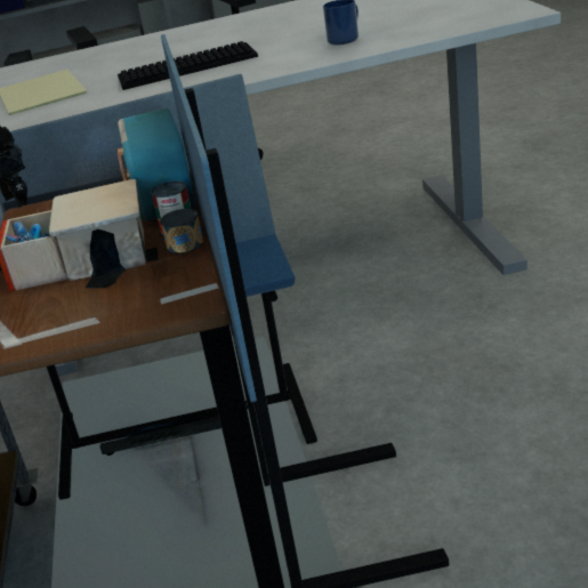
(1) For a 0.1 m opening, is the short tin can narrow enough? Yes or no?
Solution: yes
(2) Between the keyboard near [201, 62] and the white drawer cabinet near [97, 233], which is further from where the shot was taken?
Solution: That's the keyboard.
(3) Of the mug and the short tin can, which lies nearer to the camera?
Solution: That would be the short tin can.
